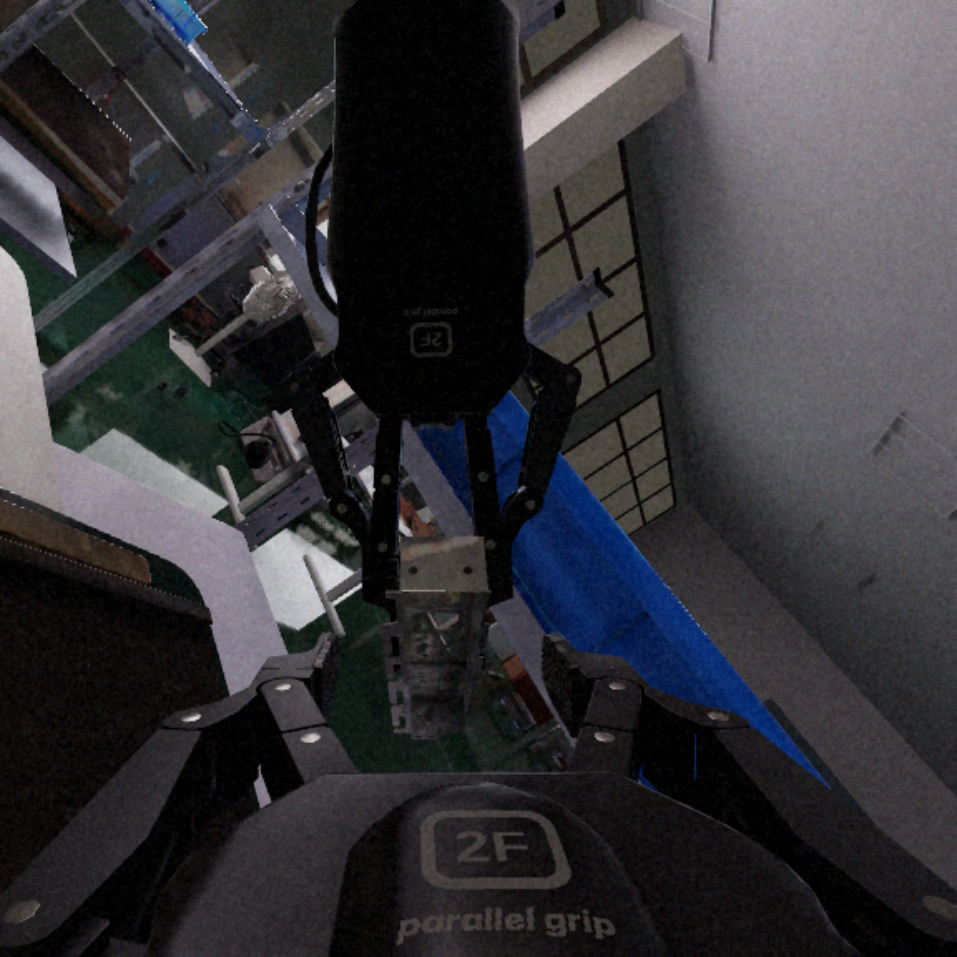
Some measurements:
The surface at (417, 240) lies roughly 6 in from the fingertips.
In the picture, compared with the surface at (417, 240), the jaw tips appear lower.
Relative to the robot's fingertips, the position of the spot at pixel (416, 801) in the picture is lower.
